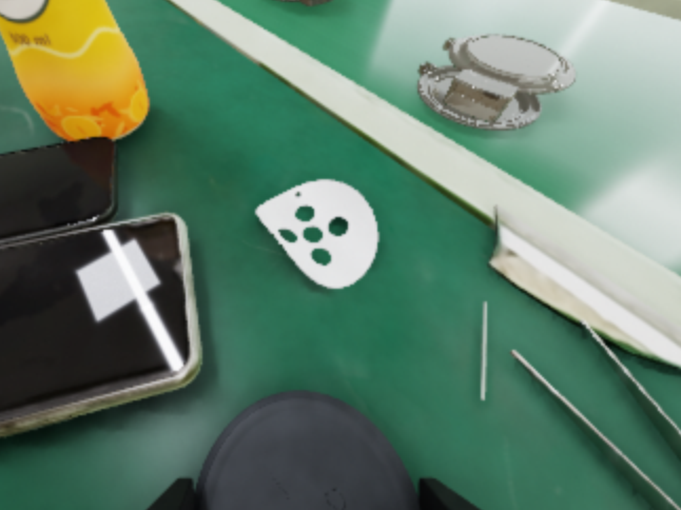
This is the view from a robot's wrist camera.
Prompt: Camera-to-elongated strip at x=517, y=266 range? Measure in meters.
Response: about 0.173 meters

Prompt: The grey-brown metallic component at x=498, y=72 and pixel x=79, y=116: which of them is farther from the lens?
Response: the grey-brown metallic component at x=498, y=72

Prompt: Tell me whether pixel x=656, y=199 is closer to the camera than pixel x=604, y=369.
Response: no

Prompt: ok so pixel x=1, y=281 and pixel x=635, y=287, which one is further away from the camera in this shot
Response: pixel x=635, y=287

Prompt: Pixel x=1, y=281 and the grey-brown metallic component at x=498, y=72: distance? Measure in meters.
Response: about 0.329 meters

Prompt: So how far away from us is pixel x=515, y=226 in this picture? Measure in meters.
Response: about 0.183 meters

